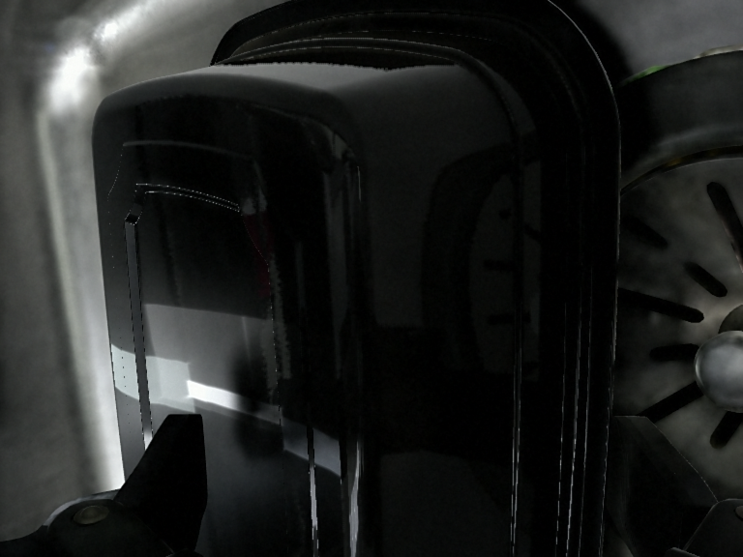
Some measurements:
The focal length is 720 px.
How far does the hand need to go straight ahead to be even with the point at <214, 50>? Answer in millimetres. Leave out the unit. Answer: 89
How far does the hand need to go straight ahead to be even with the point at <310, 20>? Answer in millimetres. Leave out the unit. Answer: 46
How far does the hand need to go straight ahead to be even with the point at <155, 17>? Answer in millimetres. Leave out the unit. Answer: 115
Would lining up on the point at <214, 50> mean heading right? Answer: No
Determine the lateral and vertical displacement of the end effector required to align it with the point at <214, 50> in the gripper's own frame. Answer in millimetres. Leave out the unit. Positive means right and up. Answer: (-59, 91)
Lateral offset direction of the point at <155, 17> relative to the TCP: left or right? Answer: left
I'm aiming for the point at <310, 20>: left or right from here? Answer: left
